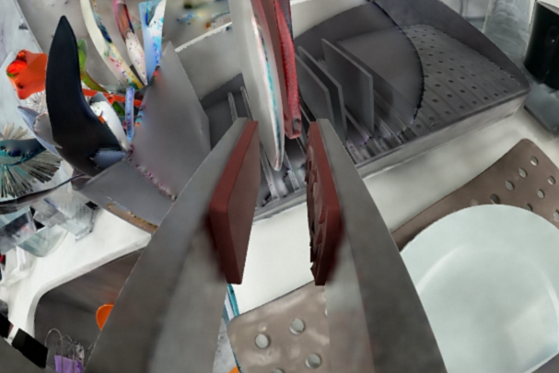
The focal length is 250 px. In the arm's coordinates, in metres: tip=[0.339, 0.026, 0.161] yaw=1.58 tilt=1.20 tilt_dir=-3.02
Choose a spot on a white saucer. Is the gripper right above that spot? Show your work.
White saucer: pixel (241, 17)
Going straight down, the gripper lands at: (329, 263)
Error right in the image ≈ -0.047 m
Error up in the image ≈ 0.185 m
Image right, in the arm's axes = (cos(yaw), sin(yaw)) = (cos(1.58), sin(1.58)) = (-0.009, 1.000)
Image up, in the arm's axes = (-sin(yaw), cos(yaw)) = (-1.000, -0.009)
Move = error right * image right + error up * image up = -0.047 * (-0.009, 1.000) + 0.185 * (-1.000, -0.009) = (-0.185, -0.049) m
New position = tip + move = (0.339, 0.026) + (-0.185, -0.049) = (0.154, -0.023) m
Distance to move = sqrt((-0.185)^2 + (-0.049)^2) = 0.191 m
Lined up (within 0.02 m)? 0.191 >= 0.02, so no
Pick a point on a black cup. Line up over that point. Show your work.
Black cup: pixel (534, 61)
Going straight down, the gripper lands at: (329, 263)
Error right in the image ≈ 0.323 m
Error up in the image ≈ 0.202 m
Image right, in the arm's axes = (cos(yaw), sin(yaw)) = (cos(1.58), sin(1.58)) = (-0.009, 1.000)
Image up, in the arm's axes = (-sin(yaw), cos(yaw)) = (-1.000, -0.009)
Move = error right * image right + error up * image up = 0.323 * (-0.009, 1.000) + 0.202 * (-1.000, -0.009) = (-0.205, 0.321) m
New position = tip + move = (0.339, 0.026) + (-0.205, 0.321) = (0.134, 0.347) m
Distance to move = sqrt((-0.205)^2 + 0.321^2) = 0.381 m
Lined up already (within 0.02 m)? 0.381 >= 0.02, so no
